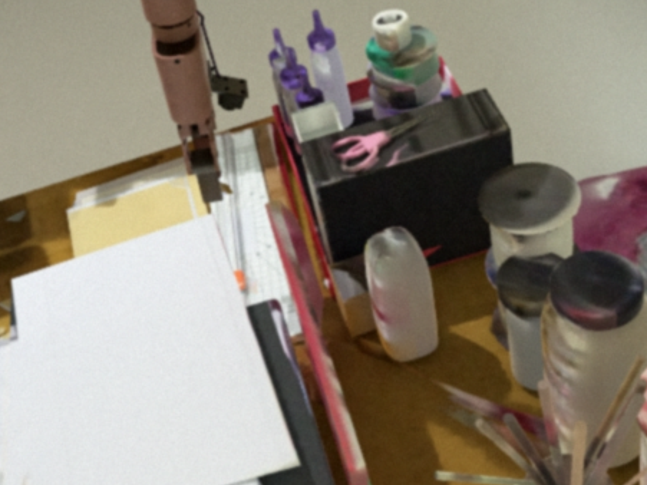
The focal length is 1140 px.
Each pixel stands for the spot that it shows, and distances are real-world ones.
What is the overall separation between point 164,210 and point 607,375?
24.54 inches

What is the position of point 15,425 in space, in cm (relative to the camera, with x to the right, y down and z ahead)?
(-26.4, 15.6, 97.3)

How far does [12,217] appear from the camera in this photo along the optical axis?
4.672 ft

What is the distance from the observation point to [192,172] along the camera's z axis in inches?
43.16

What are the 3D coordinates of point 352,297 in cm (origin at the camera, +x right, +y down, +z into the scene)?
(2.9, 5.6, 115.7)

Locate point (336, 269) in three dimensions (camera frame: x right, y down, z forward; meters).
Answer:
(0.013, 0.027, 1.187)

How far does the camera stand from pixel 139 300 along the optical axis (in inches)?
41.33

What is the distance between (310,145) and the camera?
1.170m

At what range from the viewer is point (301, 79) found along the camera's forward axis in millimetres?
1278

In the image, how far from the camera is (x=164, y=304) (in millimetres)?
1041

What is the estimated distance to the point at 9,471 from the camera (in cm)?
94.0

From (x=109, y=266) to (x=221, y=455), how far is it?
26.0 cm

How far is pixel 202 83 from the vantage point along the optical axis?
1.032m

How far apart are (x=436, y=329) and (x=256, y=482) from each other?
0.324 meters

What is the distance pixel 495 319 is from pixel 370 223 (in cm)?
16.2

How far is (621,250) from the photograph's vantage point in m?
2.100

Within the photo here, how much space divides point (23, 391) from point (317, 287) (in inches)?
12.15
